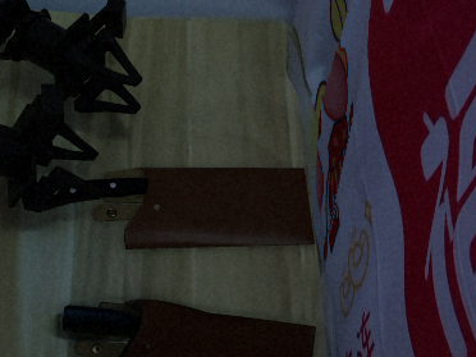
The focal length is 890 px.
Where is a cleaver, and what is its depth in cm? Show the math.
Pixel: (81, 320)
Edges: (61, 318), (136, 324)
Size in the image = √((136 - 61)² + (324 - 318)²) = 75 px
True size ≈ 8.2 cm
Distance from the camera = focal length × true size / size in the image = 890 × 8.2 / 75 = 97.3 cm
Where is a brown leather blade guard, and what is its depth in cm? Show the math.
Pixel: (282, 213)
Edges: (93, 208), (309, 208)
Size in the image = 309 - 93 = 216 px
True size ≈ 26.7 cm
Distance from the camera = focal length × true size / size in the image = 890 × 26.7 / 216 = 110.0 cm
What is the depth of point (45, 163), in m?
1.010
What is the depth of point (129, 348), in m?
0.979
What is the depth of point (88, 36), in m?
1.060
